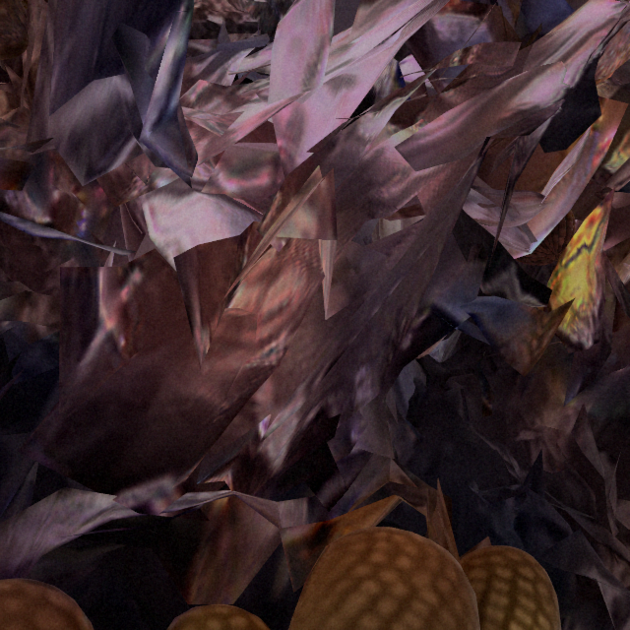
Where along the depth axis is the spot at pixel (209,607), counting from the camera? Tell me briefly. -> The distance between the lens and the spot at pixel (209,607) is 219mm.
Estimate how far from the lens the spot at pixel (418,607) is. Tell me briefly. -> Seen from the camera, the spot at pixel (418,607) lies at a depth of 191mm.
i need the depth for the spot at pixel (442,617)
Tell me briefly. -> The distance between the lens and the spot at pixel (442,617) is 192mm.
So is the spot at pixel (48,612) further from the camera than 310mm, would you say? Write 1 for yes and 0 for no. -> 0
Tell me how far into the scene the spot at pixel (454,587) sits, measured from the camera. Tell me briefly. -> The distance between the lens and the spot at pixel (454,587) is 202mm.
